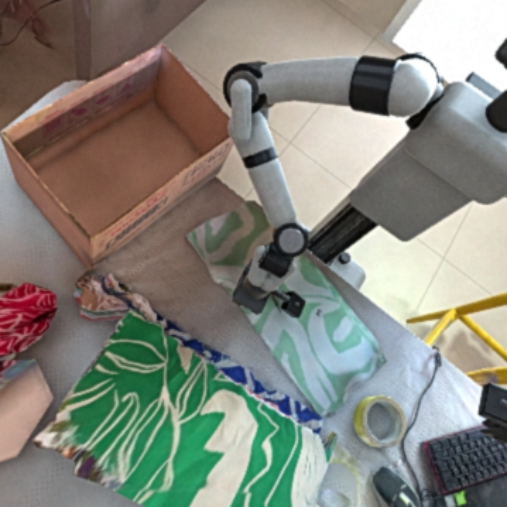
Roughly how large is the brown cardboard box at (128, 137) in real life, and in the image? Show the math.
Actual size ≈ 43.6 cm
Endpoints: (36, 208), (200, 84)
Size in the image = √((200 - 36)² + (208 - 84)²) = 206 px
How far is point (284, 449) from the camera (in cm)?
101.1
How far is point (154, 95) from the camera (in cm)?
133.2
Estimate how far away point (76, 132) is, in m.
1.203
